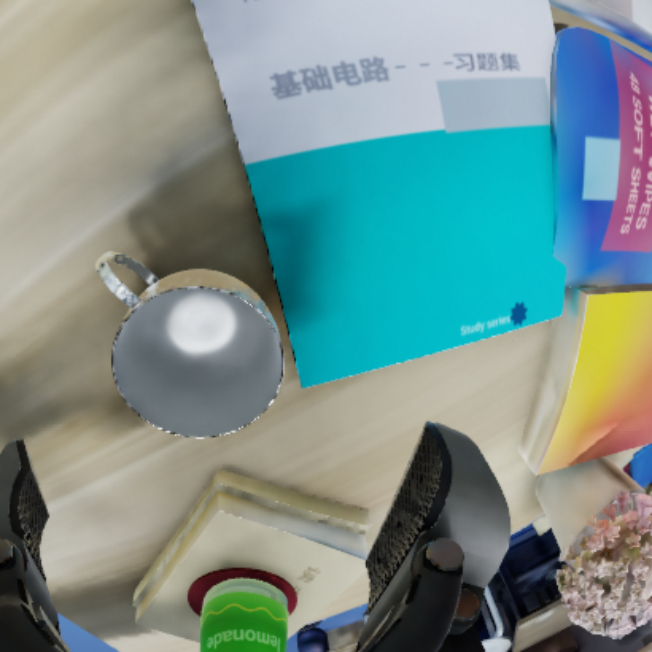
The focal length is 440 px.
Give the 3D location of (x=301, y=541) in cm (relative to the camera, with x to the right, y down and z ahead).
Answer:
(-1.2, 14.9, 28.3)

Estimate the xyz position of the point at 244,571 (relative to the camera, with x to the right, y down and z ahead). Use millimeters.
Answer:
(-52, 178, 283)

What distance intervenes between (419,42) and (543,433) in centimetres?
27.4

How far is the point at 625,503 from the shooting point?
0.27 metres

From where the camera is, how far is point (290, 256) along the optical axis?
222 millimetres

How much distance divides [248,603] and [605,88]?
1.319ft

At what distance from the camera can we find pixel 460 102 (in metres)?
0.21

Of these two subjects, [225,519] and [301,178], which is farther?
[225,519]

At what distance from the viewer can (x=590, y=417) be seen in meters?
0.30

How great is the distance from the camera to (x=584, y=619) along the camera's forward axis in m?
0.26

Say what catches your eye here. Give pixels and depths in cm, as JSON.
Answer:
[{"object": "pink artificial flower pot", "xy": [617, 549], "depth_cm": 26.1}, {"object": "cream book", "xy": [317, 554], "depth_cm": 29.0}, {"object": "teal white book", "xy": [355, 86], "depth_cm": 19.5}, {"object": "orange yellow book", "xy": [620, 361], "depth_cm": 29.2}, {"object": "shiny metal container", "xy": [217, 384], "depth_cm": 24.3}]

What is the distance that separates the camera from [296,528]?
0.29 meters

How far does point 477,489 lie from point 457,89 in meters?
0.20

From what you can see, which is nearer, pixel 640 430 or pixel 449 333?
pixel 449 333

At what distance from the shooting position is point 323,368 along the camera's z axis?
0.25 m

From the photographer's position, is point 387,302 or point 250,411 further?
point 387,302

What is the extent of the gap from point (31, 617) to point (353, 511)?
1.000 feet

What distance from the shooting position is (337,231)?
0.22 meters
